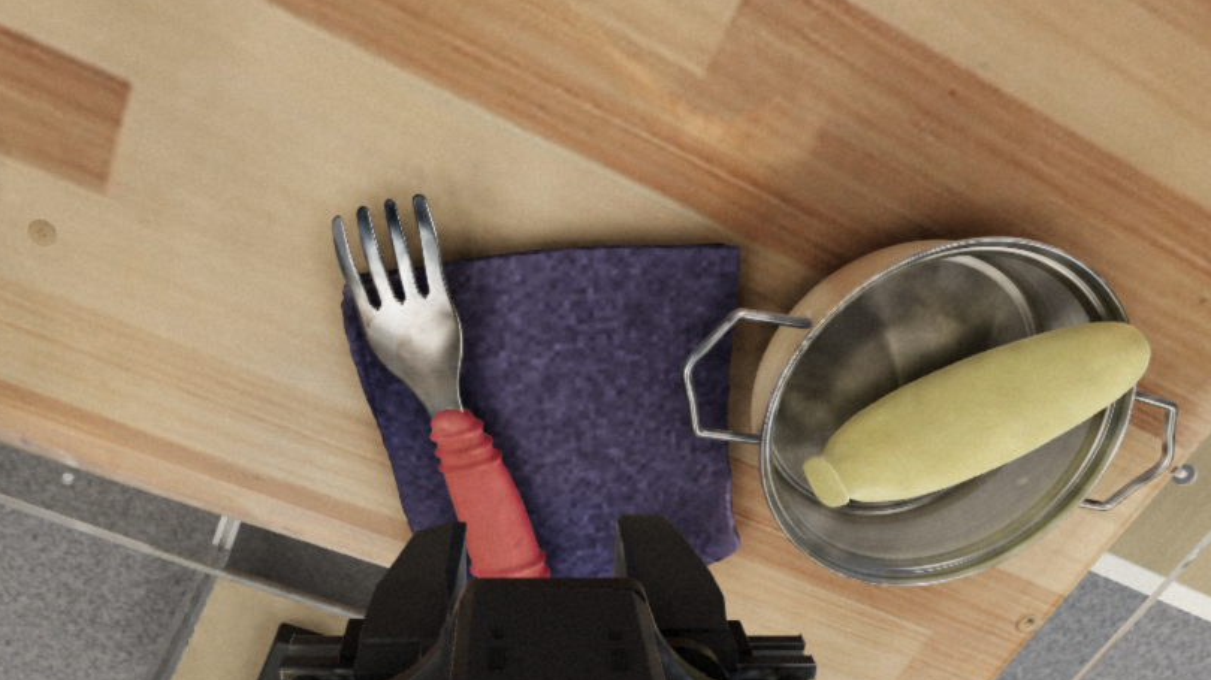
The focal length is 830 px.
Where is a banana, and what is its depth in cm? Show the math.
Location: (980, 428)
Opposite edges: (956, 363), (1000, 464)
Apparent size = √((1000 − 956)² + (464 − 363)²) = 110 px
Physical size ≈ 3.0 cm
Depth = focal length × physical size / apparent size = 830 × 3.0 / 110 = 22.6 cm
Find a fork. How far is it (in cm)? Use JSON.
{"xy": [500, 528], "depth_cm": 24.2}
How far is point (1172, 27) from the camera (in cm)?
21.2
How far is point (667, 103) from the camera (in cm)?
21.2
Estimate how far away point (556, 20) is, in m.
0.202
